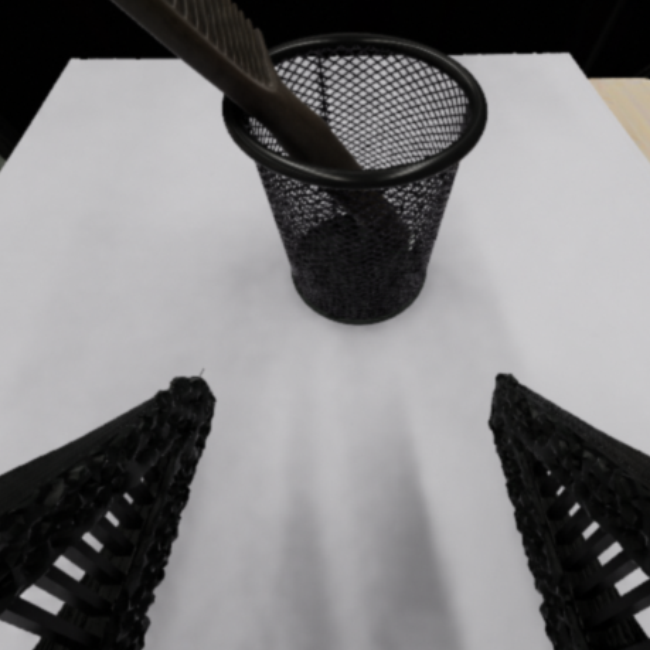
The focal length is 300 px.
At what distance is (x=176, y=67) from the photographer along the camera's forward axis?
1.036ft

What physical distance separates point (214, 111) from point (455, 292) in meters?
0.26

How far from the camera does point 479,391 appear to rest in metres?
0.14

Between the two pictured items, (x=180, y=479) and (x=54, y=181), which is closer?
(x=180, y=479)

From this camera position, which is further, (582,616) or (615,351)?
(615,351)

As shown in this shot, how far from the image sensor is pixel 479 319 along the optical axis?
163 millimetres

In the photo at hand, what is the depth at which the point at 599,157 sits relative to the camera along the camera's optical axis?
212 mm

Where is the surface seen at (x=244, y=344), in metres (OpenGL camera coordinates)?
(-0.039, -0.012, -0.176)

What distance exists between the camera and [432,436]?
0.14 metres

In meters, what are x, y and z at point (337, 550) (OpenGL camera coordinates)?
(0.009, -0.095, -0.126)

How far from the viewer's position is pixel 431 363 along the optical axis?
0.510 ft

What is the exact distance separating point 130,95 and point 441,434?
37.3 cm

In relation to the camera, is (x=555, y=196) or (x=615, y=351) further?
(x=555, y=196)

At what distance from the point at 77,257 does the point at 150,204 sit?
5.6 centimetres

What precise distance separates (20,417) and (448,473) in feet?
0.69

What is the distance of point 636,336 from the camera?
0.474 feet

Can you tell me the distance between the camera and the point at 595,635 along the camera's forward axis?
55 mm

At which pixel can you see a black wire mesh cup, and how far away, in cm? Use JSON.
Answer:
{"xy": [473, 125], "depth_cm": 8.9}
